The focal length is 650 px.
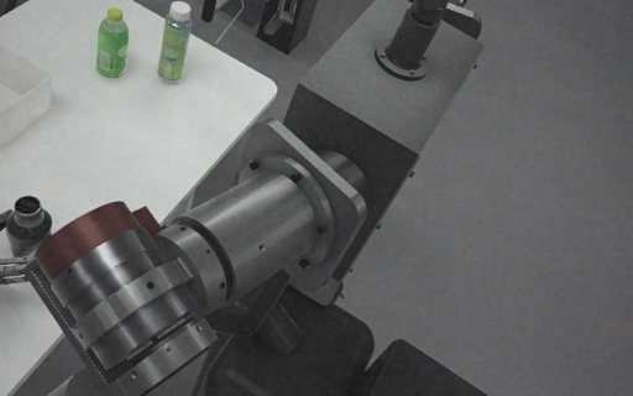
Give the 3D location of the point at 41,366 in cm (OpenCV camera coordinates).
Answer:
(-74.3, 45.6, 174.7)

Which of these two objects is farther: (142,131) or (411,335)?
(411,335)

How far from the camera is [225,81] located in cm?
148.5

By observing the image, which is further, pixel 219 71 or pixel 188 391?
pixel 188 391

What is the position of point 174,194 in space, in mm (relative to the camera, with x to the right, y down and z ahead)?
(-273, -6, 1245)

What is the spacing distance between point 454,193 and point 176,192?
163.1 centimetres

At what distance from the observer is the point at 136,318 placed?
0.545 metres

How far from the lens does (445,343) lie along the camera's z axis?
2188 millimetres

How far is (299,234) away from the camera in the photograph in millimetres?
682

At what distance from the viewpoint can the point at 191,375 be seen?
1.815 m

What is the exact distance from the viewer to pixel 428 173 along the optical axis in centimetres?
267.6

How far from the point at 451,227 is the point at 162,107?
4.821 ft

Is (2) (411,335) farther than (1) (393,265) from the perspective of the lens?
No

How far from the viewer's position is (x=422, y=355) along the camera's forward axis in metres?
1.005

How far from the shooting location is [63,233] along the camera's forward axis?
553 millimetres

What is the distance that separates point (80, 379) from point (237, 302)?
1.086ft

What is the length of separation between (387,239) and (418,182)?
0.353 m

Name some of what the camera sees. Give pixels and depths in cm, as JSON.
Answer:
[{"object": "white capped green bottle", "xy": [172, 58], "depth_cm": 137.5}]
